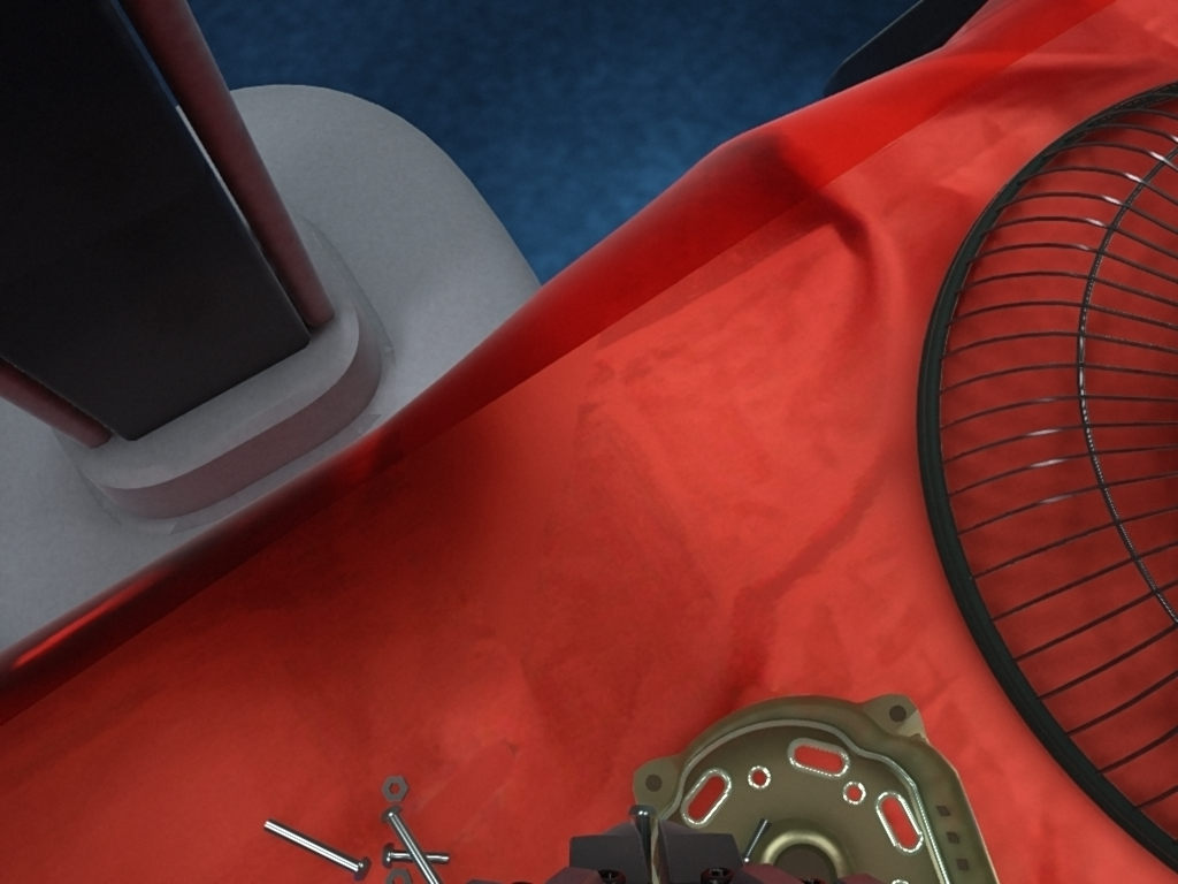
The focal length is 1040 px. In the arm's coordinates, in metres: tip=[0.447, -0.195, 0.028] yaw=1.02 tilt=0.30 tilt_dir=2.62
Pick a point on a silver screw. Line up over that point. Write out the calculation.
Silver screw: at (328, 851)
Where the gripper would land: (636, 825)
Error right in the image: about -0.077 m
Error up in the image: about -0.005 m
Image right, in the arm's axes = (cos(yaw), sin(yaw)) = (cos(1.02), sin(1.02)) = (0.523, 0.852)
Image up, in the arm's axes = (-sin(yaw), cos(yaw)) = (-0.852, 0.523)
Move = error right * image right + error up * image up = -0.077 * (0.523, 0.852) + (-0.005) * (-0.852, 0.523) = (-0.036, -0.068) m
Target = tip + move = (0.447, -0.195) + (-0.036, -0.068) = (0.411, -0.263) m
Distance to move = sqrt((-0.036)^2 + (-0.068)^2) = 0.077 m
Lined up to begin with (within 0.02 m)? 0.077 >= 0.02, so no
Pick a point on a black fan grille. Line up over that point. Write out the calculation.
Black fan grille: at (995, 660)
Where the gripper would land: (636, 825)
Error right in the image: about 0.094 m
Error up in the image: about 0.039 m
Image right, in the arm's axes = (cos(yaw), sin(yaw)) = (cos(1.02), sin(1.02)) = (0.523, 0.852)
Image up, in the arm's axes = (-sin(yaw), cos(yaw)) = (-0.852, 0.523)
Move = error right * image right + error up * image up = 0.094 * (0.523, 0.852) + 0.039 * (-0.852, 0.523) = (0.016, 0.100) m
Target = tip + move = (0.447, -0.195) + (0.016, 0.100) = (0.463, -0.095) m
Distance to move = sqrt(0.016^2 + 0.100^2) = 0.101 m
Lined up to begin with (within 0.02 m)? 0.101 >= 0.02, so no
